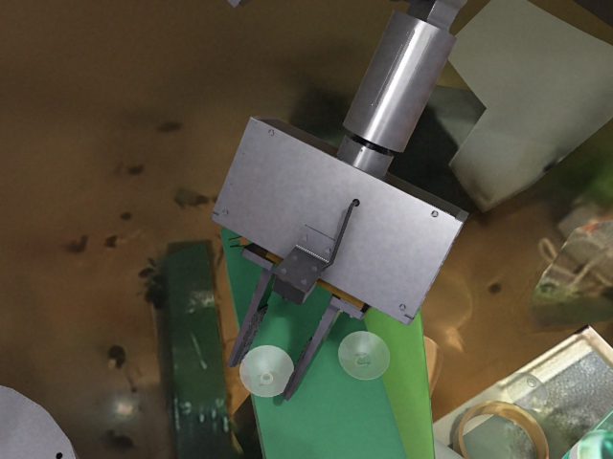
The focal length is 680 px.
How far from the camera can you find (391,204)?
46.1 cm

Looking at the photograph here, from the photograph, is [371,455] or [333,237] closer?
[333,237]

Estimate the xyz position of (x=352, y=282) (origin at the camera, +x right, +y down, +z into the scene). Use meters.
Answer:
(0.032, 0.037, 0.479)

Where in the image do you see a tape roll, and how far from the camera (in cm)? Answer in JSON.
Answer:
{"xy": [481, 407], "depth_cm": 68.9}

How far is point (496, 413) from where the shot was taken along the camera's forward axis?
706 mm

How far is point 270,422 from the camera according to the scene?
539mm

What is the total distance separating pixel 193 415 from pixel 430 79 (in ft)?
3.795

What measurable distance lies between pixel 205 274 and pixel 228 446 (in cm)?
43.5

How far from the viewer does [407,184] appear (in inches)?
19.37

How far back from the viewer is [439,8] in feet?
1.430

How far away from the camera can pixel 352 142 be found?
468 mm

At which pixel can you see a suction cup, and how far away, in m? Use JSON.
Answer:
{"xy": [261, 364], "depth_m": 0.551}

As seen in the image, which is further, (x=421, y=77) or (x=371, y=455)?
(x=371, y=455)

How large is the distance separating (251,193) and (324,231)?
0.060 metres

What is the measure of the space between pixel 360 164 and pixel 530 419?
0.368m

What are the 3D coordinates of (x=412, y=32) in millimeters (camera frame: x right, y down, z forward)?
(68, -126, 438)

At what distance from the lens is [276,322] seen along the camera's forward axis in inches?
23.11

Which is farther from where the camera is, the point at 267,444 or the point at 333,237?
the point at 267,444

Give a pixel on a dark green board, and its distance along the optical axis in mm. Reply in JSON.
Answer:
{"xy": [183, 377], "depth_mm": 1502}

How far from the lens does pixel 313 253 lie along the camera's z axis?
1.582 ft
